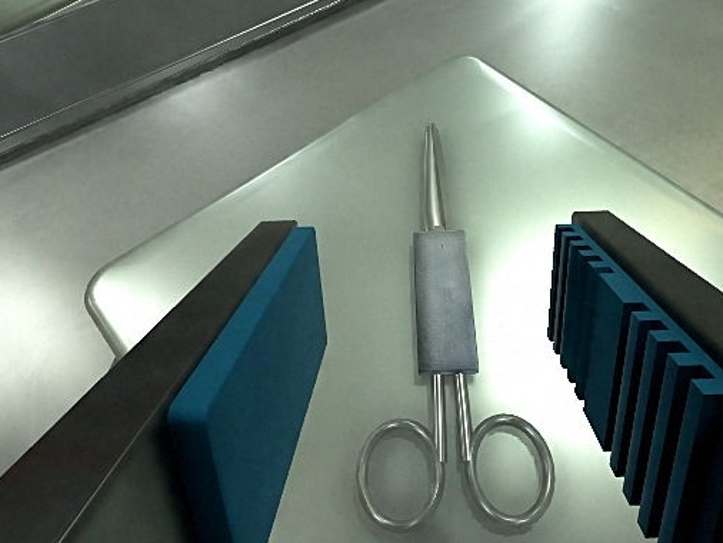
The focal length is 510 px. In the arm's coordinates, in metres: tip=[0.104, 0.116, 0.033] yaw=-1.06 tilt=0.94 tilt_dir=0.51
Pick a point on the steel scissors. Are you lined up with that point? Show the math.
Steel scissors: at (450, 340)
Going straight down, the gripper lands at: (432, 401)
Offset right in the image ≈ 0.006 m
Offset up in the image ≈ 0.017 m
Image right, in the arm's axes = (cos(yaw), sin(yaw)) = (cos(-1.06), sin(-1.06)) = (0.489, -0.872)
Image up, in the arm's axes = (-sin(yaw), cos(yaw)) = (0.872, 0.489)
Move = offset right * image right + offset up * image up = 0.006 * (0.489, -0.872) + 0.017 * (0.872, 0.489) = (0.018, 0.003) m
Target = tip + move = (0.104, 0.116) + (0.018, 0.003) = (0.122, 0.119) m
Distance to move = sqrt(0.018^2 + 0.003^2) = 0.018 m
Lined up (within 0.02 m)? 0.018 < 0.02, so yes
